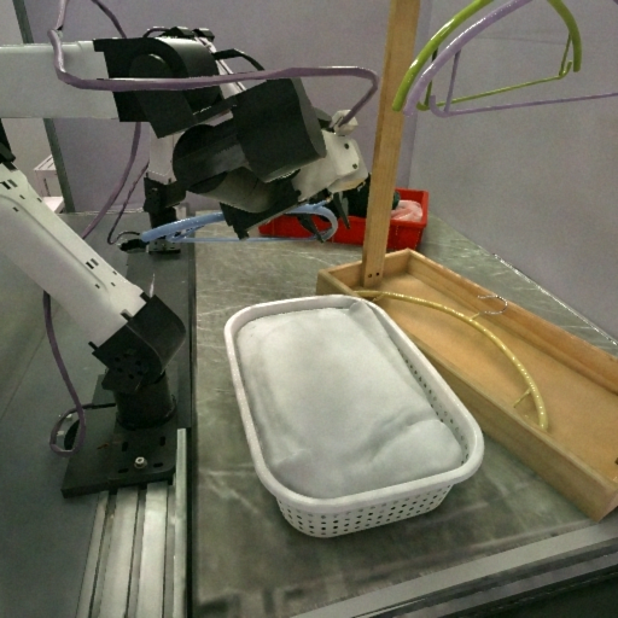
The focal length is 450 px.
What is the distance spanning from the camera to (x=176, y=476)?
507 mm

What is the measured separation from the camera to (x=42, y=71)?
0.35 meters

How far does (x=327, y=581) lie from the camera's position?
0.41 meters

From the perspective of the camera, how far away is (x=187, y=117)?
0.34 metres

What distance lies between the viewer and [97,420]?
559 mm

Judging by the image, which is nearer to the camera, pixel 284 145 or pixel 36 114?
pixel 284 145

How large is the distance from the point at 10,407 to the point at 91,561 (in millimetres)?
282

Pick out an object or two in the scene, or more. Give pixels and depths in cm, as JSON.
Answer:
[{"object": "green hanger", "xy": [455, 19], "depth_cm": 45.9}, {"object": "white basket", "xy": [441, 388], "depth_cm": 52.0}, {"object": "purple hanger", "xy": [454, 45], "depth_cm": 43.3}, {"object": "blue hanger", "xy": [170, 227], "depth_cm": 49.6}, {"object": "yellow hanger", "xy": [507, 354], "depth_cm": 66.8}]

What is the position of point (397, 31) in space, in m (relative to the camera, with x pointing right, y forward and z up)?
(0.135, 0.678, 0.421)

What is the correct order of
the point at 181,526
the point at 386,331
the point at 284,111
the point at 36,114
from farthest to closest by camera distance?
the point at 386,331, the point at 181,526, the point at 36,114, the point at 284,111

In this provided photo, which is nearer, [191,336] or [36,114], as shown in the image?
[36,114]

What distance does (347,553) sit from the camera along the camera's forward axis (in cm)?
43.6

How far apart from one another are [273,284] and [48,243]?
0.52 metres

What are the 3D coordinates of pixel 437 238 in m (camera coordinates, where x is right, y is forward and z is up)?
(0.337, 1.167, 0.185)

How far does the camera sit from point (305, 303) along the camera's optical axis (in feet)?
2.24

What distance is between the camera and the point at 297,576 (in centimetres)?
41.6

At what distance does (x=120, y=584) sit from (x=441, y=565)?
30.0 cm

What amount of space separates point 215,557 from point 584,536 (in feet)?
1.24
